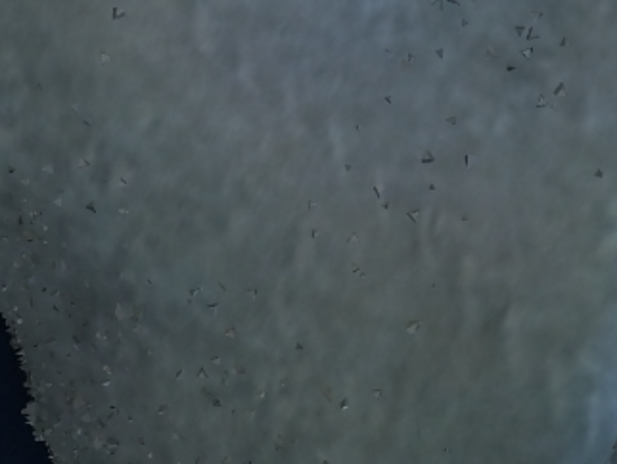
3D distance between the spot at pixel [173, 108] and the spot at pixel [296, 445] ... 1.3 inches
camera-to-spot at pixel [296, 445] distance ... 5.0 inches
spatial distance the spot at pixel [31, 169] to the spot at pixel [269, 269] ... 1.0 inches
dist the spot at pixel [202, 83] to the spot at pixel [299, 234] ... 0.6 inches
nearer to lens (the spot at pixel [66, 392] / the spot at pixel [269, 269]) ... the spot at pixel [269, 269]
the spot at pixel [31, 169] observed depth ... 5.1 inches
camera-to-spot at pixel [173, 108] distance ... 4.9 inches
